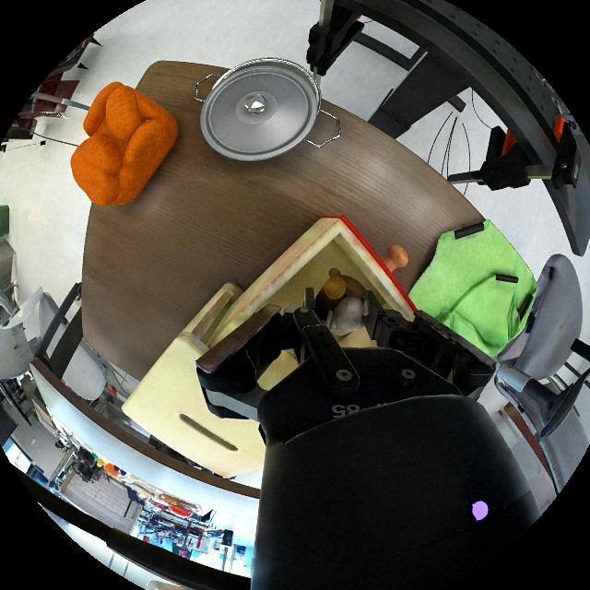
Prompt: The silver lid at pixel (260,112) nearer to the lens than the spot at (181,485)? Answer yes or no.
Response: yes

Prompt: Compute the depth of the silver pot at pixel (288,65) in camera coordinates.
Response: Somewhere near 12.7 cm.

Prompt: Range to the spot at (258,404)?
Response: Around 7.5 cm.

Prompt: Can you tell how far the spot at (266,420) is from the camera?
Response: Close to 6.5 cm.

Prompt: What's the distance to the spot at (383,113) from the camera position?
Response: Roughly 34.3 cm.

Prompt: What distance separates the spot at (262,198) from the camera?
Response: Roughly 20.0 cm.

Prompt: Find the depth of the spot at (88,324).
Response: Looks like 26.2 cm.

